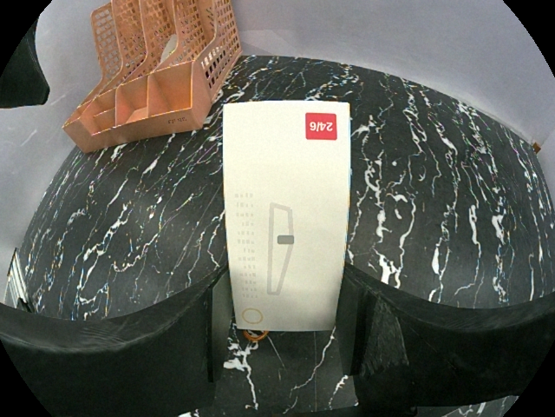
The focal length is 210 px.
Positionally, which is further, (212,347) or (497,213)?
(497,213)

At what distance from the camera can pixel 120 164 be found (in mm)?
280

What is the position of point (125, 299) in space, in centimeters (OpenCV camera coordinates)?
(-17.0, 10.1, 17.8)

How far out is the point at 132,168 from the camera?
0.884ft

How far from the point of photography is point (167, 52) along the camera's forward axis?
0.332 metres

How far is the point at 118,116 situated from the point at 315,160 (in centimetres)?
37.6

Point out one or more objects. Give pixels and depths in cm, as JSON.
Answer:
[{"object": "orange divided organizer box", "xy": [122, 116], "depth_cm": 28.2}]

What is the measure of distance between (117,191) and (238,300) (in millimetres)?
279

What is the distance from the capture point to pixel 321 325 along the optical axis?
97 millimetres

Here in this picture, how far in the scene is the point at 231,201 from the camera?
0.283 ft

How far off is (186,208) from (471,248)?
0.326 m

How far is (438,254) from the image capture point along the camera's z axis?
0.167m

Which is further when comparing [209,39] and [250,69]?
[209,39]

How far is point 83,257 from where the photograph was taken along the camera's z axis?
207 mm

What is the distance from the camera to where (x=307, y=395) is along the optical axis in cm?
12.6

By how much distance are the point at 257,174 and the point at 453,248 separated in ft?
0.715

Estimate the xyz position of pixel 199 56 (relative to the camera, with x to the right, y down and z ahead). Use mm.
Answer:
(-116, -227, 243)
